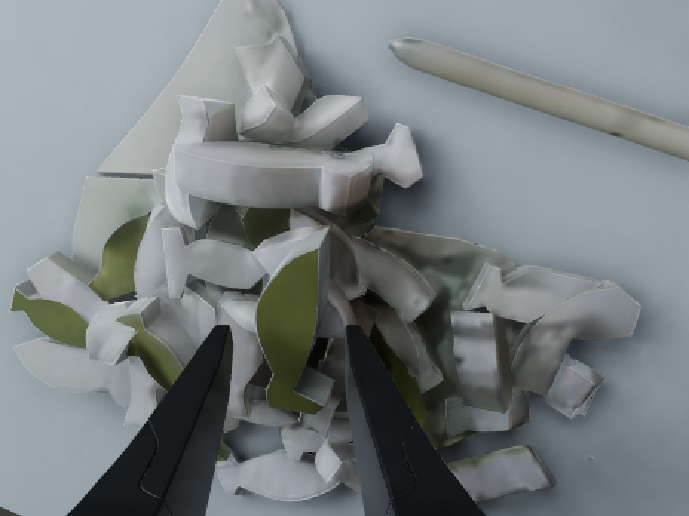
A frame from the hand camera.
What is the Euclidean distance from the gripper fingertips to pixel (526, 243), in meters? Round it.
Something like 0.09 meters.
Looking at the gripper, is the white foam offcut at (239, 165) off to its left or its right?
My answer: left.
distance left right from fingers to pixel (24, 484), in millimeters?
Just about 141 millimeters left.
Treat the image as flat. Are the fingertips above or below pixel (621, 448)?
The fingertips appear above pixel (621, 448) in the image.
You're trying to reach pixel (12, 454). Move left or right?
I'd say left.
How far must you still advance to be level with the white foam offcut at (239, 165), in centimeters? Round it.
3 centimeters ahead.
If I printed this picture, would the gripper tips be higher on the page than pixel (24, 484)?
Yes.
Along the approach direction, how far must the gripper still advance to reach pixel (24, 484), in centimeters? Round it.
Pixel (24, 484): 1 centimeter.
